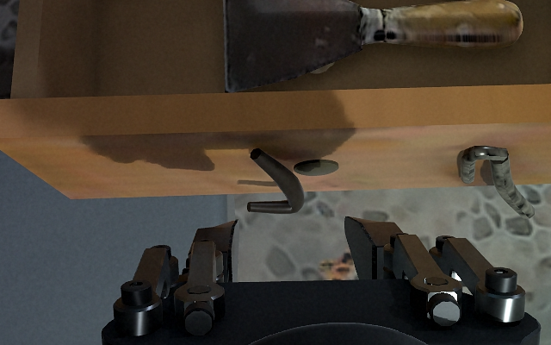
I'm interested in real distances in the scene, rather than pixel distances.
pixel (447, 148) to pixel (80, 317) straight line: 473 millimeters
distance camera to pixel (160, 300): 121 millimeters
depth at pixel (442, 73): 329 millimeters
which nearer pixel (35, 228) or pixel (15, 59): pixel (15, 59)
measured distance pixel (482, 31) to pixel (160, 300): 260 millimeters
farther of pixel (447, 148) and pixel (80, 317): pixel (80, 317)
